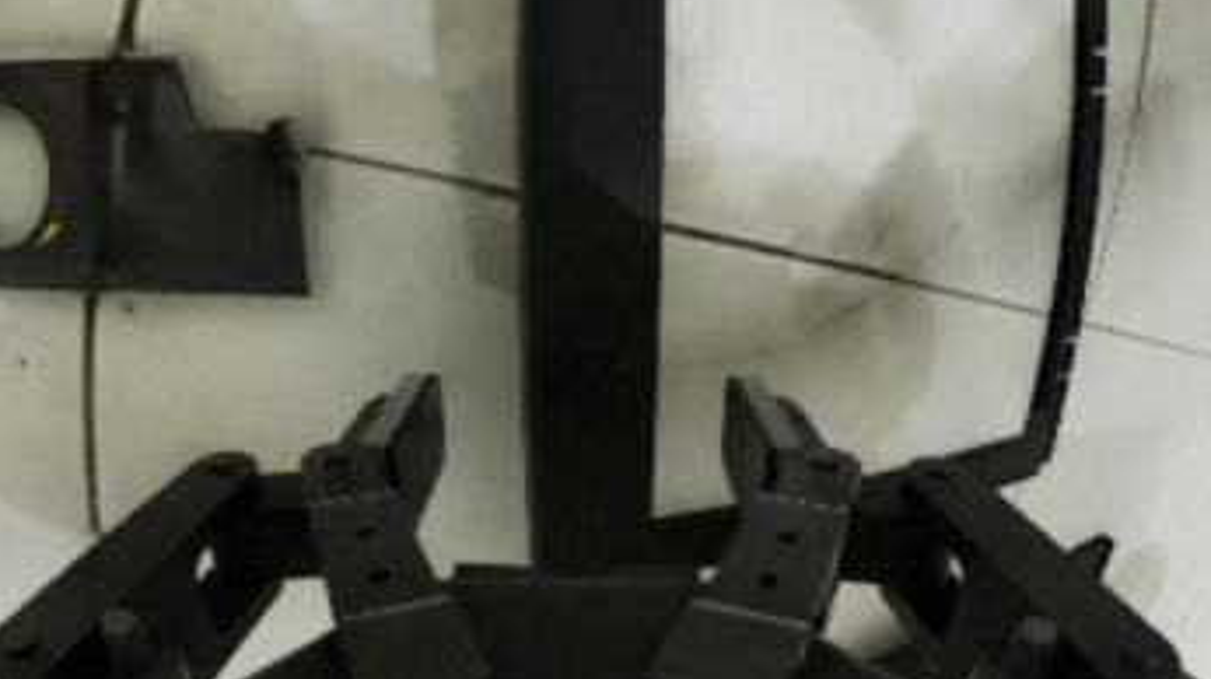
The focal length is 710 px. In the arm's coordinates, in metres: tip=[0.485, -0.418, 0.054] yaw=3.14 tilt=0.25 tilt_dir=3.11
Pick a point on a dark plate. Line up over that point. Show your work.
Dark plate: at (89, 117)
Where the gripper would land: (571, 399)
Offset right in the picture ≈ -0.130 m
Offset up in the picture ≈ 0.069 m
Picture right, in the arm's axes = (cos(yaw), sin(yaw)) = (cos(3.14), sin(3.14)) = (-1.000, 0.002)
Picture up, in the arm's axes = (-sin(yaw), cos(yaw)) = (-0.002, -1.000)
Move = offset right * picture right + offset up * picture up = -0.130 * (-1.000, 0.002) + 0.069 * (-0.002, -1.000) = (0.130, -0.069) m
New position = tip + move = (0.485, -0.418) + (0.130, -0.069) = (0.615, -0.487) m
Distance to move = sqrt(0.130^2 + (-0.069)^2) = 0.147 m
Lined up before moving (within 0.02 m)? 0.147 >= 0.02, so no
